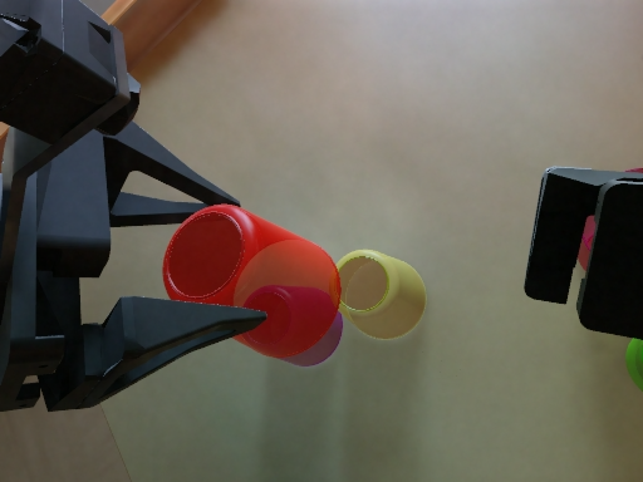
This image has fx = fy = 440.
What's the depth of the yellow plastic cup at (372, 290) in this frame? 33.2 cm
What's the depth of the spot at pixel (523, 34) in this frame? 43.0 cm
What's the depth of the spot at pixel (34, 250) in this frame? 13.5 cm
